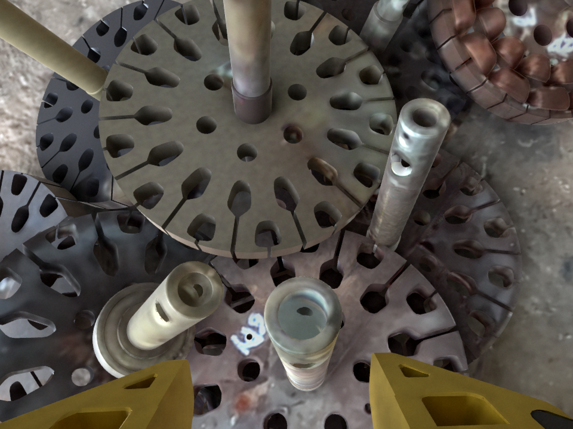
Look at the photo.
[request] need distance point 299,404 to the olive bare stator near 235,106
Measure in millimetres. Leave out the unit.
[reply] 133
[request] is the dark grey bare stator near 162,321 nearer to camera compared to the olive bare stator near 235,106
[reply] Yes
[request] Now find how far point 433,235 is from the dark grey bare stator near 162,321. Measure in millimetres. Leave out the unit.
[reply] 150
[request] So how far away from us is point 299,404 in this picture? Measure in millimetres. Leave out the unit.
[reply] 169
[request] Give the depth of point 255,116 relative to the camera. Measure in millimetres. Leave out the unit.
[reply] 185
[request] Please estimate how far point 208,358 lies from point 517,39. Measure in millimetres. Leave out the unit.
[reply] 231
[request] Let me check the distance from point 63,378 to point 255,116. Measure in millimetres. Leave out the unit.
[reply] 139
